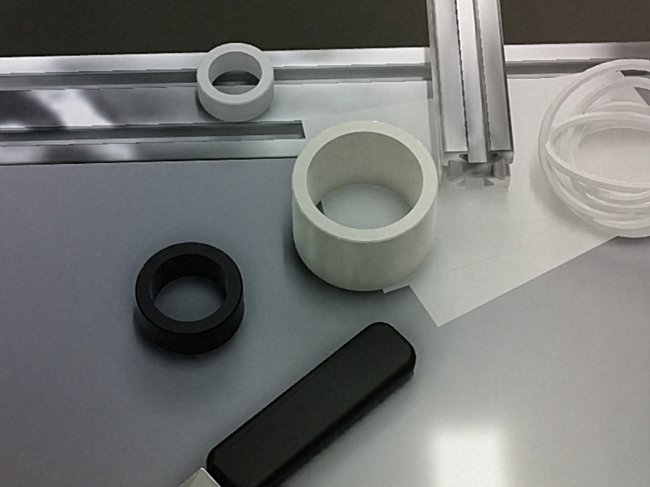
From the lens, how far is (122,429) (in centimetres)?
73.9

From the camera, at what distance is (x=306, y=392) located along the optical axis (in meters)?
0.734

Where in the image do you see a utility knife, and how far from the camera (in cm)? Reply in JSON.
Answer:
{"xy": [375, 376], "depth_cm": 73.8}

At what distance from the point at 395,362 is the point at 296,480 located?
62 mm

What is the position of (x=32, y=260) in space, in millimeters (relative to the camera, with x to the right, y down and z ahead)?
(-124, 7, 780)

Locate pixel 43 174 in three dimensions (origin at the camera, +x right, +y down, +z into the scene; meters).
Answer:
(-0.123, -0.030, 0.803)

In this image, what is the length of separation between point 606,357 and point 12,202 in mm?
262

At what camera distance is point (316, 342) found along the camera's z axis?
2.491 ft

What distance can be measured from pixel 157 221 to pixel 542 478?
7.80 inches

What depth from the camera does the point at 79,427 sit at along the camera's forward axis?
0.740 meters

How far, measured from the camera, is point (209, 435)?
0.738m

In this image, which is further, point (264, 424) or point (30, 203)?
point (30, 203)

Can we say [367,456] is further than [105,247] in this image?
No

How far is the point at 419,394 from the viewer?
747 mm

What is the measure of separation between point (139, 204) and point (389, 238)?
4.77 inches

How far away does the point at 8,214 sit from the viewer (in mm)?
792

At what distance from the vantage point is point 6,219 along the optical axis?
0.791m
